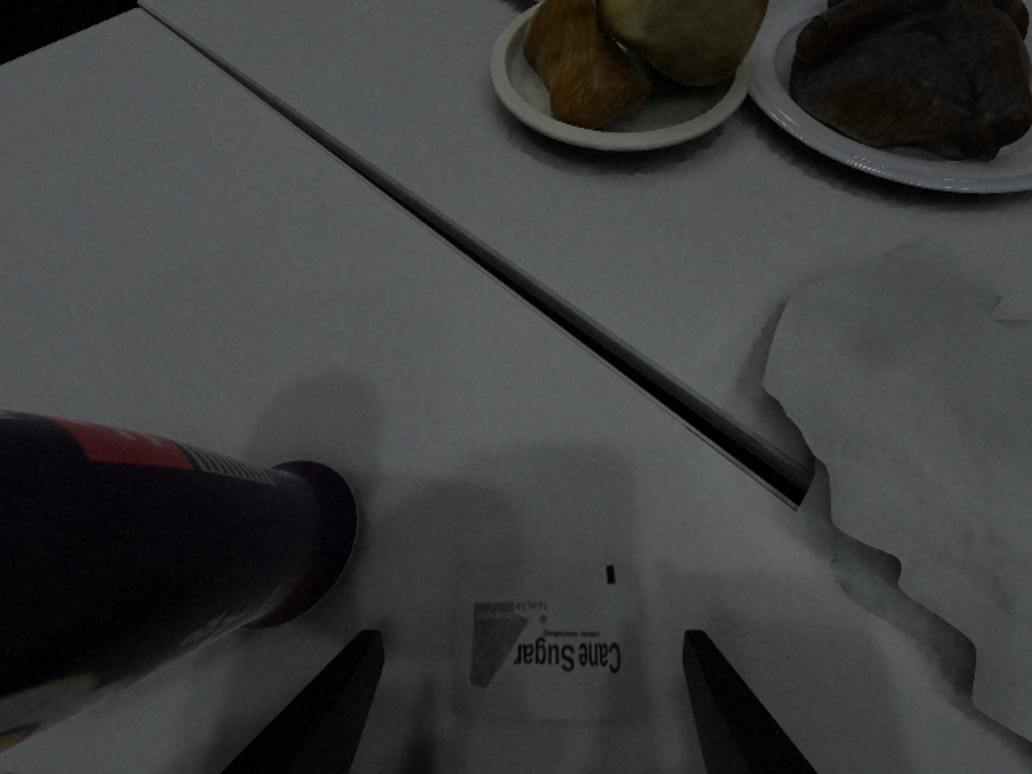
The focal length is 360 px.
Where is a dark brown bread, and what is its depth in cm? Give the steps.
Position in the image: (951, 86)
Edge pixels: (799, 34), (1031, 74)
Size in pixels = √((1031 − 799)² + (74 − 34)²) = 235 px
True size ≈ 11.4 cm
Distance from the camera = focal length × true size / size in pixels = 360 × 11.4 / 235 = 17.5 cm
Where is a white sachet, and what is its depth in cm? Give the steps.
Position in the image: (559, 666)
Edge pixels: (454, 639), (640, 639)
Size in pixels = 640 − 454 = 186 px
True size ≈ 5.6 cm
Distance from the camera = focal length × true size / size in pixels = 360 × 5.6 / 186 = 10.8 cm
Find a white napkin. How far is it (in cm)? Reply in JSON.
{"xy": [983, 450], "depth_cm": 12.4}
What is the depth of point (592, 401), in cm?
14.0
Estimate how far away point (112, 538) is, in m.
0.055
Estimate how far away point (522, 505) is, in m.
0.126
